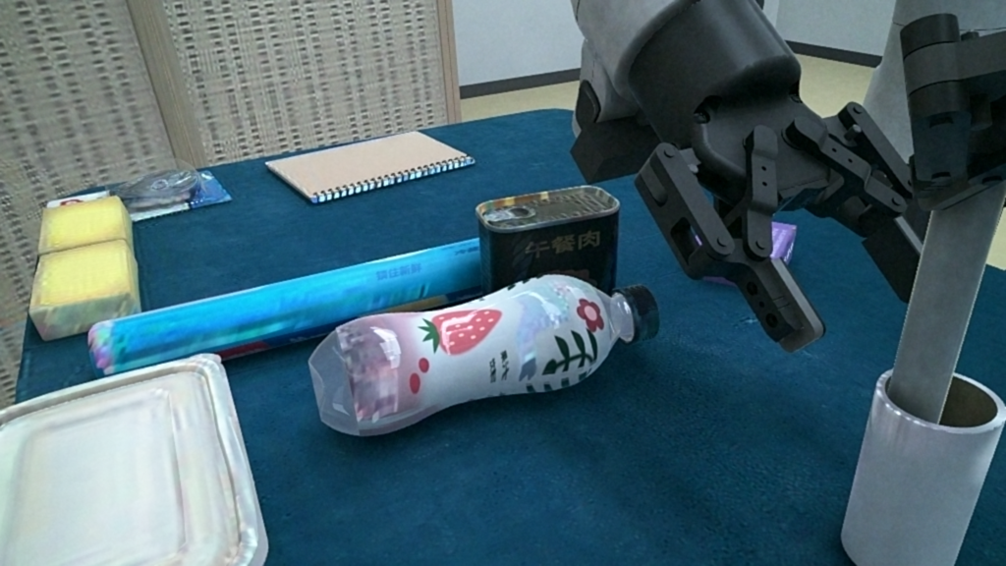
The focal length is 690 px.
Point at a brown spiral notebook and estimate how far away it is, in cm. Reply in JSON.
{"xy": [358, 160], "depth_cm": 84.0}
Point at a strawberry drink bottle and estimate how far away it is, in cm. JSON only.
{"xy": [538, 328], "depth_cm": 39.9}
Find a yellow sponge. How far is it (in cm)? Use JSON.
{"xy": [59, 277], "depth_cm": 54.8}
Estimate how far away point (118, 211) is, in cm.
66.9
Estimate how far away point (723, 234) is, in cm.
29.5
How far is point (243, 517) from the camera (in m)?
0.30
